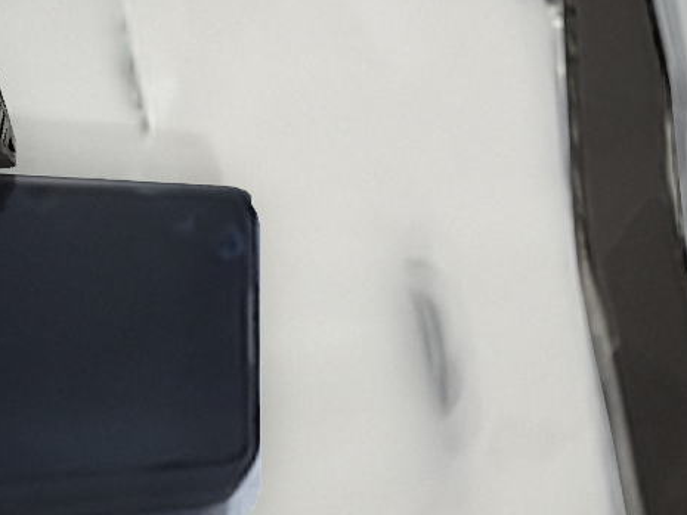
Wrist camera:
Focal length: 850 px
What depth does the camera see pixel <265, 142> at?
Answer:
approximately 23.4 centimeters
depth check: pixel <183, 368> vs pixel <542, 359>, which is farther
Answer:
pixel <542, 359>
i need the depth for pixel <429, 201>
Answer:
approximately 25.1 centimeters
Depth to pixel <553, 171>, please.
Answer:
approximately 26.6 centimeters
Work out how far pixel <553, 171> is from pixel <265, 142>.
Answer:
approximately 9.3 centimeters
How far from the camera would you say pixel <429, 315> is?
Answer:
approximately 24.8 centimeters
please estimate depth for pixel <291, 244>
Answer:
approximately 23.6 centimeters
